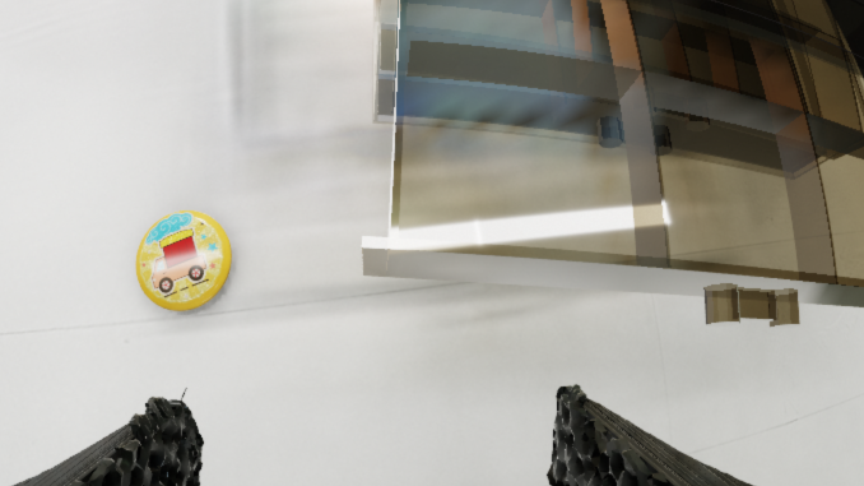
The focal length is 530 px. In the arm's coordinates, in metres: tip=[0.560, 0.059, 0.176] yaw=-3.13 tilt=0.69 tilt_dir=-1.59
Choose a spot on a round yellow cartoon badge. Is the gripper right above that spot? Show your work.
Round yellow cartoon badge: at (170, 263)
Spot straight below the gripper: (370, 407)
Gap right in the picture ~ -0.081 m
Gap up in the picture ~ 0.058 m
Picture right, in the arm's axes = (cos(yaw), sin(yaw)) = (cos(-3.13), sin(-3.13)) = (-1.000, -0.012)
Picture up, in the arm's axes = (-sin(yaw), cos(yaw)) = (0.012, -1.000)
Move = gap right * picture right + gap up * picture up = -0.081 * (-1.000, -0.012) + 0.058 * (0.012, -1.000) = (0.082, -0.057) m
Target = tip + move = (0.560, 0.059) + (0.082, -0.057) = (0.642, 0.002) m
Distance to move = sqrt(0.082**2 + (-0.057)**2) = 0.100 m
Lined up (within 0.02 m)? 0.100 >= 0.02, so no
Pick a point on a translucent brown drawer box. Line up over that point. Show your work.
Translucent brown drawer box: at (591, 4)
Spot straight below the gripper: (370, 407)
Gap right in the picture ~ 0.082 m
Gap up in the picture ~ 0.135 m
Picture right, in the arm's axes = (cos(yaw), sin(yaw)) = (cos(-3.13), sin(-3.13)) = (-1.000, -0.012)
Picture up, in the arm's axes = (-sin(yaw), cos(yaw)) = (0.012, -1.000)
Move = gap right * picture right + gap up * picture up = 0.082 * (-1.000, -0.012) + 0.135 * (0.012, -1.000) = (-0.080, -0.136) m
Target = tip + move = (0.560, 0.059) + (-0.080, -0.136) = (0.480, -0.077) m
Distance to move = sqrt((-0.080)**2 + (-0.136)**2) = 0.158 m
Lined up to begin with (within 0.02 m)? 0.158 >= 0.02, so no
